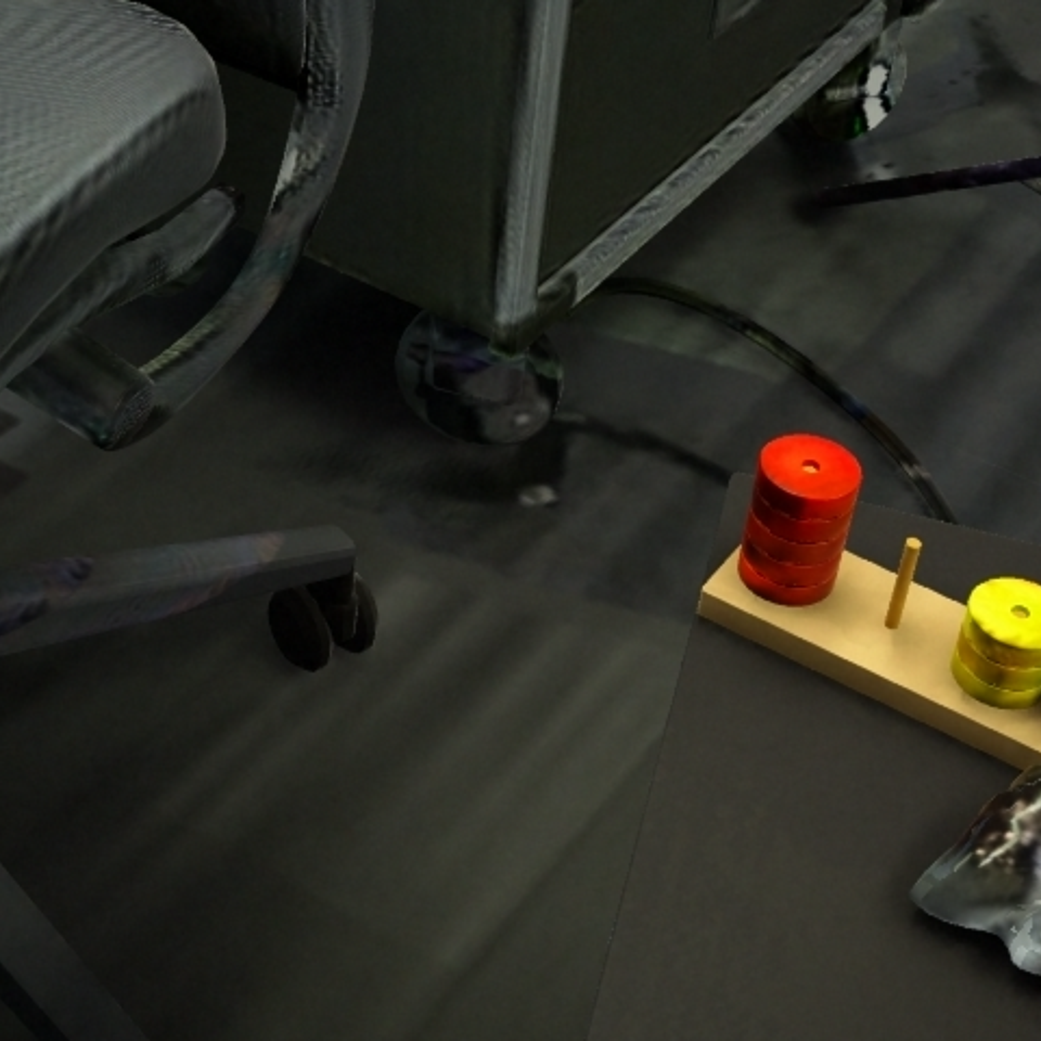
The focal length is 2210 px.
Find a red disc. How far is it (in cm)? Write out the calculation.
Pixel: (823, 497)
Opposite edges: (756, 464), (858, 490)
Apparent span = √((858 - 756)² + (490 - 464)²) = 105 px
Physical span ≈ 3.6 cm
Depth = focal length × physical span / apparent span = 2210 × 3.6 / 105 = 75.8 cm
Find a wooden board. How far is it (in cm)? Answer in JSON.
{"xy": [907, 660], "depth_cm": 78.0}
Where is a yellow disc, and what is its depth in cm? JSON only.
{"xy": [994, 601], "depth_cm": 76.4}
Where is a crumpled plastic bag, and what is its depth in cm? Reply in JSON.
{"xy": [1035, 885], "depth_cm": 68.8}
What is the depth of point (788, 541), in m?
0.77
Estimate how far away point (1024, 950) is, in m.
0.68
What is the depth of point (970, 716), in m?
0.76
